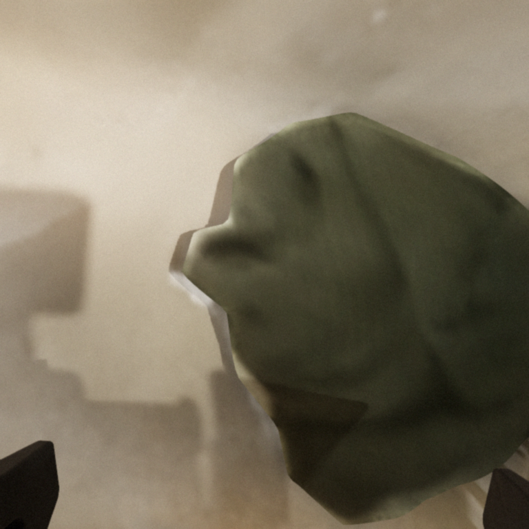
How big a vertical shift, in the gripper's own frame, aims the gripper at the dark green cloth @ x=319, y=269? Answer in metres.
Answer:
Go 0.021 m up.
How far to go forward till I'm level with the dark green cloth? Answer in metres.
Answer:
0.064 m in the pointing direction.
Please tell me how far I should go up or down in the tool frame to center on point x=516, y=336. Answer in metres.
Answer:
The up/down move of the end effector in its own frame that lines it up with point x=516, y=336 is 0.011 m up.
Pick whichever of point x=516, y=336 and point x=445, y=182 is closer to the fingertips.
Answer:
It's point x=516, y=336 that's closer.
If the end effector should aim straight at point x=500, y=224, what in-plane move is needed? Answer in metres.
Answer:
0.065 m to the right and 0.037 m up in the end effector's frame.
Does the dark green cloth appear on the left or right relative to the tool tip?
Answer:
Right, no doubt.
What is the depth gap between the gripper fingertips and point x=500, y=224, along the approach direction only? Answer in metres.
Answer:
Approximately 0.064 m.
